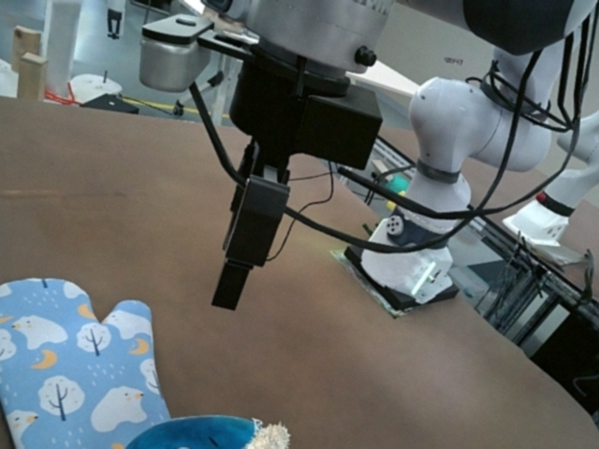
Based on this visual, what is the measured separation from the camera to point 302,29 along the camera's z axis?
266mm

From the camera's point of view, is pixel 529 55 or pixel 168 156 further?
pixel 168 156

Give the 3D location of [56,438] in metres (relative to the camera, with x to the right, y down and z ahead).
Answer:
(-0.216, 0.190, 0.417)

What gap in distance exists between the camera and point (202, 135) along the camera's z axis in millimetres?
1206

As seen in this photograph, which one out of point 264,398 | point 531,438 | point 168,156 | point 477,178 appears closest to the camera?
point 264,398

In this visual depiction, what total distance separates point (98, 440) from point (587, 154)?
5.027 ft

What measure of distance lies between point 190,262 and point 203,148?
0.461 metres

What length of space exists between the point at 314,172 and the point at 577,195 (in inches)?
34.72

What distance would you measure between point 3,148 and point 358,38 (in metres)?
0.787

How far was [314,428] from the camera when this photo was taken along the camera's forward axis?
575 mm

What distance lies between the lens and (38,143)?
88.5 cm

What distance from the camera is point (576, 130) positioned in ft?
1.607

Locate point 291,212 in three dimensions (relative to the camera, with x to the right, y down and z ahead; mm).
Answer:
(-5, -8, 322)

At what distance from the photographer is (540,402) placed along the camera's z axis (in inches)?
31.08

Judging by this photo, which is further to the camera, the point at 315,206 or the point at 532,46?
the point at 315,206

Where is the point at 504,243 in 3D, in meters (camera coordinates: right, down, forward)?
(0.679, 0.064, 1.497)

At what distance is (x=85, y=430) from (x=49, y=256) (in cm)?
30.7

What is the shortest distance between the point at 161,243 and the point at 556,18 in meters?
0.650

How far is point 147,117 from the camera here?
46.02 inches

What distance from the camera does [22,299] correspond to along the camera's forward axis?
1.746 feet

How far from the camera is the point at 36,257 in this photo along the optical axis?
645 mm

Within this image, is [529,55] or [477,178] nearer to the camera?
[529,55]

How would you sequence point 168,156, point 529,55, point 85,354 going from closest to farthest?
point 85,354
point 529,55
point 168,156
